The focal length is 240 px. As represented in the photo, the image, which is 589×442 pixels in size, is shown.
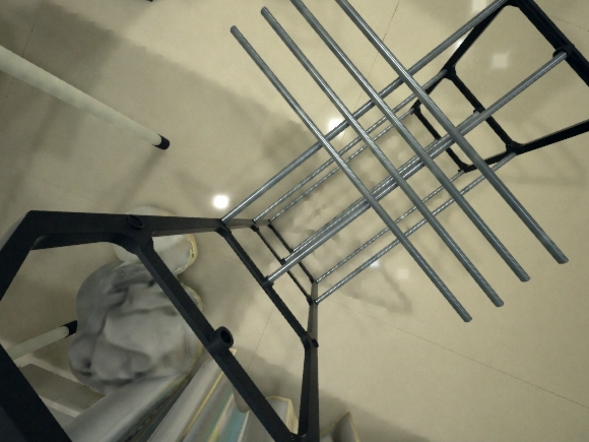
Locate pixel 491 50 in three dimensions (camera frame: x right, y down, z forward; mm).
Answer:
(452, -390, 524)

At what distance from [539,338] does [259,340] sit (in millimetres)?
645

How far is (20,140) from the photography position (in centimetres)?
59.5

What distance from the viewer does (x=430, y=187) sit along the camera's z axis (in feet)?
1.75

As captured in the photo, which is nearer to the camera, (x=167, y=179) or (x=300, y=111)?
(x=300, y=111)

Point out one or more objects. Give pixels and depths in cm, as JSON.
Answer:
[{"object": "grey rod", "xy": [382, 159], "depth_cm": 24.5}, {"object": "black rack", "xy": [28, 424], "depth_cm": 5.9}]

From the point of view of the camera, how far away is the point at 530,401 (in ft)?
1.71

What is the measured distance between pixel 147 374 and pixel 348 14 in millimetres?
658

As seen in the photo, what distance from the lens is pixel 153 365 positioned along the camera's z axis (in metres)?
0.47

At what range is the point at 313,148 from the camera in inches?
10.25

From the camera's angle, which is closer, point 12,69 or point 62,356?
point 12,69

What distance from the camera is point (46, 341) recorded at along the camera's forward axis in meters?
0.52

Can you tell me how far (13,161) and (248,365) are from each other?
2.459 ft

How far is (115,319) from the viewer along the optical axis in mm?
465

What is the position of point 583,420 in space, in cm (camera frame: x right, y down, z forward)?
(66.3, 45.4, 51.5)

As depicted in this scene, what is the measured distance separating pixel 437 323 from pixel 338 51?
0.58 meters

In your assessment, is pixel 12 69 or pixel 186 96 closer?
pixel 12 69

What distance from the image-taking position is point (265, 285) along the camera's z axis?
26.3 centimetres
